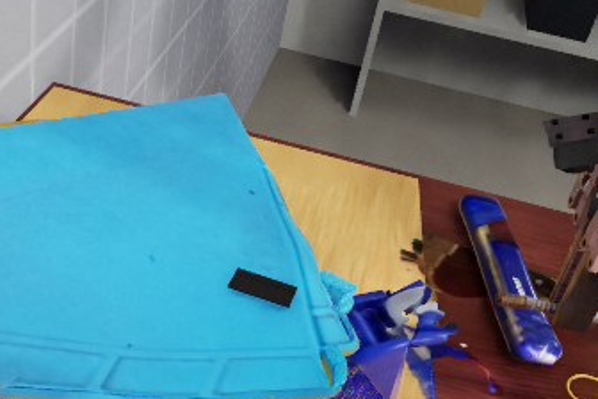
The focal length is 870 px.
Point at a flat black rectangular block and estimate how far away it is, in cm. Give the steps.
Position in the image: (239, 280)
Endpoints: (233, 277), (293, 297)
Span in pixels = √((293 − 233)² + (297 − 277)²) = 63 px
Actual span ≈ 3.8 cm
Depth = focal length × actual span / span in pixels = 870 × 3.8 / 63 = 52.5 cm
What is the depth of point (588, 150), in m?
0.469
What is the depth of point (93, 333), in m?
0.470
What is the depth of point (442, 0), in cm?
235.1
